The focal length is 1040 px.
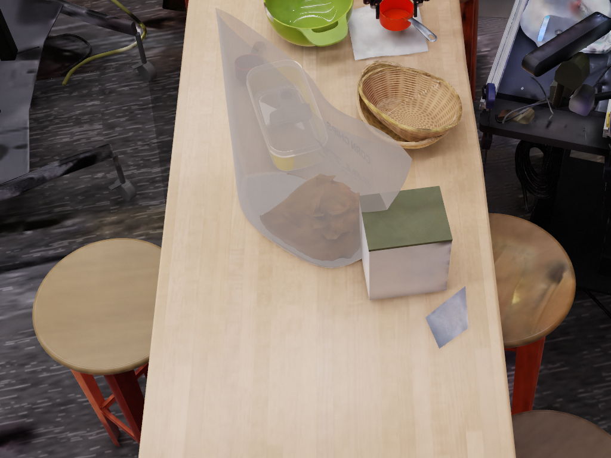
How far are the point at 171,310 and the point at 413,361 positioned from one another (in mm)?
432

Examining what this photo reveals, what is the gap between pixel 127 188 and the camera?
317.7cm

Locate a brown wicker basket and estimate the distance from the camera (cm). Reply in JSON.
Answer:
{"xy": [412, 101], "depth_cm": 207.5}

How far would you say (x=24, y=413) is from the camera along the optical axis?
281.7cm

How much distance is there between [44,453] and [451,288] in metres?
1.401

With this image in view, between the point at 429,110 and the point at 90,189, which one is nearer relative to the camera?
the point at 429,110

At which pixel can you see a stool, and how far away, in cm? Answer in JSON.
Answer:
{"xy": [81, 322], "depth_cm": 219.5}

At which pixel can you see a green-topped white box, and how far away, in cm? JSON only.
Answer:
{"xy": [394, 238], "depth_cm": 170.5}

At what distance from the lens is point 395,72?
2066 millimetres

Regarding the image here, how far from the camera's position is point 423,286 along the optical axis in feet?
5.925

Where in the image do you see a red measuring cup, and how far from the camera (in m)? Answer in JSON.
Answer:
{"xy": [401, 14], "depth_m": 2.200}

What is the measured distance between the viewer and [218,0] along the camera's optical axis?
7.581 ft

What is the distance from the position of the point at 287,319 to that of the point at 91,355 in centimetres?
54.1

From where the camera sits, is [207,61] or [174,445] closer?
[174,445]

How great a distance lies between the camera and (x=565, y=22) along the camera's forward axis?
233.0 centimetres

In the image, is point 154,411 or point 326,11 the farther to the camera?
point 326,11

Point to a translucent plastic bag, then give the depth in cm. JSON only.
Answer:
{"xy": [310, 193], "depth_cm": 176.1}

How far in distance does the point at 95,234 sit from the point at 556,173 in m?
1.398

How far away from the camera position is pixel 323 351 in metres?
1.768

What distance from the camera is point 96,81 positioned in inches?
139.67

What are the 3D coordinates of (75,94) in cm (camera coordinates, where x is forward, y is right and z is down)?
(351.8, -77.6, -45.4)

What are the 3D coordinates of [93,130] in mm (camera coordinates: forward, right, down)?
(3415, -692, -321)
